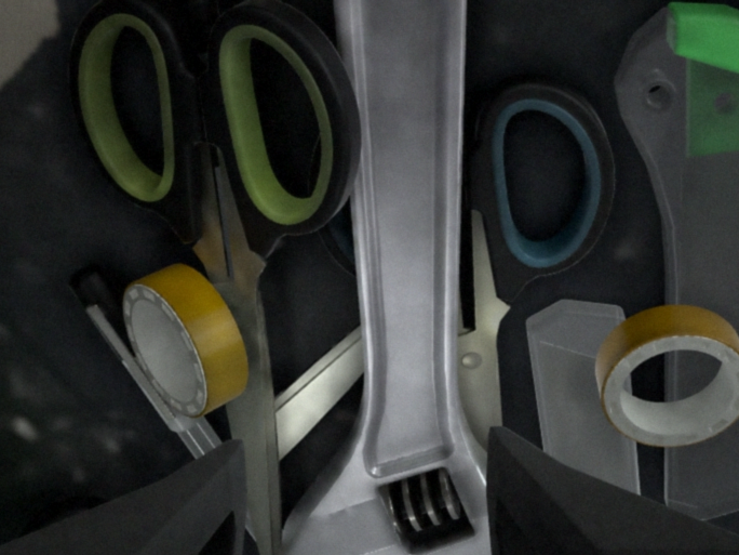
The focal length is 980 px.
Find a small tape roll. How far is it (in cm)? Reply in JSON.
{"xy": [191, 375], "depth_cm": 24.4}
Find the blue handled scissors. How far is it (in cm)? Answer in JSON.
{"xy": [496, 280], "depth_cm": 23.4}
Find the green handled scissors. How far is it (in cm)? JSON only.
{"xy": [230, 111], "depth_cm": 19.7}
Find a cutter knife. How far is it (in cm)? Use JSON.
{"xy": [714, 230], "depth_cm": 22.1}
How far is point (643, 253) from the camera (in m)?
0.24
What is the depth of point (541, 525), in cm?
13.1
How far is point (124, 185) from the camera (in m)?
0.22
